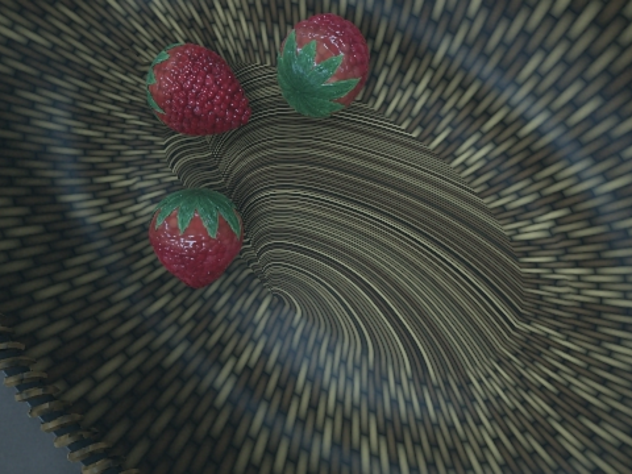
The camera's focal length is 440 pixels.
The red strawberry located at [191, 254] is at a depth of 5.4 inches.
Between the spot at pixel [624, 159] and the spot at pixel [187, 137], the one that lies farther from the camera is the spot at pixel [187, 137].
Relative to the camera, the spot at pixel [307, 29] sits at a depth of 5.5 inches.
The distance of the red strawberry located at [191, 254] from the spot at pixel [307, 29] is about 3.2 inches.
Measured from the camera, the spot at pixel [105, 240] is 6.7 inches away.
